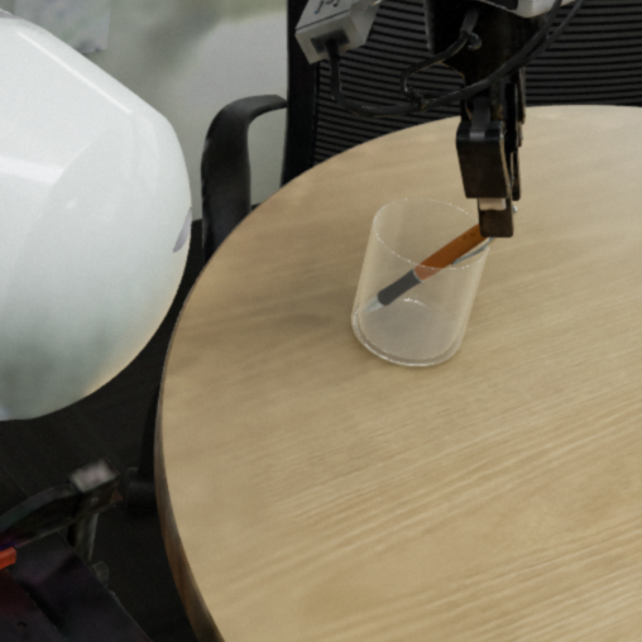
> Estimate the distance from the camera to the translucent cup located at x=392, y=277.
About 113.9 centimeters.
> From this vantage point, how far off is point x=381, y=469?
About 109.9 centimeters.
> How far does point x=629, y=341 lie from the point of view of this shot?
About 124.9 centimeters.
